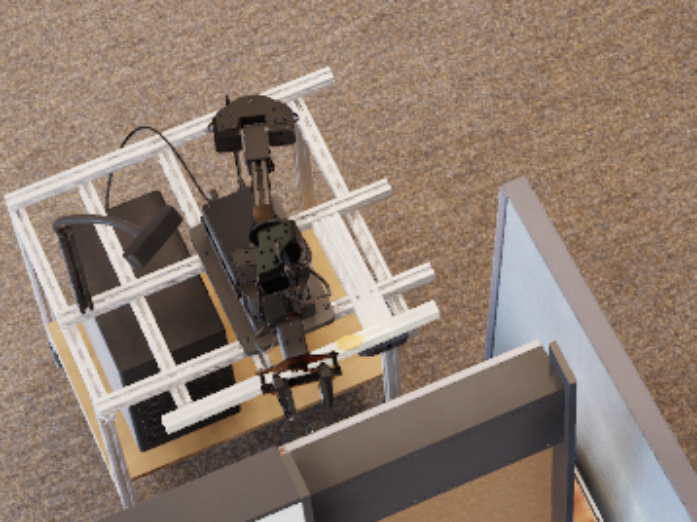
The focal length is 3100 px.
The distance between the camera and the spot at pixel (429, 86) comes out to 16.4 ft.
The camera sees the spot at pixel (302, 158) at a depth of 14.9 ft.
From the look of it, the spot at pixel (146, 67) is 16.5 ft from the camera.
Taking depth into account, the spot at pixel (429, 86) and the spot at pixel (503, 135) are 0.5 ft apart.
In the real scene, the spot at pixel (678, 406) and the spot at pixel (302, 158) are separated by 2.3 ft, point to point.
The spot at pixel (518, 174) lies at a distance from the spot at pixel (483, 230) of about 0.4 ft.
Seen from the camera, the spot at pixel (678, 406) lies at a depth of 15.4 ft.
